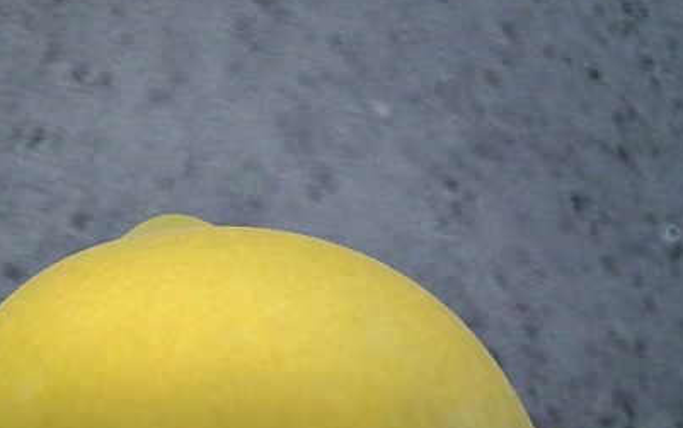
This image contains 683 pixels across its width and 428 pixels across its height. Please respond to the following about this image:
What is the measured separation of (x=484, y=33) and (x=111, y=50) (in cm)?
6.8

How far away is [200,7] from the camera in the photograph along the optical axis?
19.0cm

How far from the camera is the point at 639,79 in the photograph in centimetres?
21.4

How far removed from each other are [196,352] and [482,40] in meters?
0.125

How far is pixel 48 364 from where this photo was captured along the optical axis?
0.097 metres

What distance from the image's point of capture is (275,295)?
10.1 centimetres

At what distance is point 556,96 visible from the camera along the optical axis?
0.673ft

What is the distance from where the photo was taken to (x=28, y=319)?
0.102 metres

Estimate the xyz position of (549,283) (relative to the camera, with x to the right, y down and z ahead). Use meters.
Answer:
(0.033, 0.011, 0.185)

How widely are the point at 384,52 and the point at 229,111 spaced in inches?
1.26

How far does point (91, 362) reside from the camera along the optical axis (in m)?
0.096

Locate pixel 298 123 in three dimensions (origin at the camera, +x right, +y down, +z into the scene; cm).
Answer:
(-0.7, -1.5, 18.5)

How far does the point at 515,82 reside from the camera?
8.02 inches

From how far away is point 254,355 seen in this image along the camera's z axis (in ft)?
0.313

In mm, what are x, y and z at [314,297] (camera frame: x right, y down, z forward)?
(-2, 7, 102)
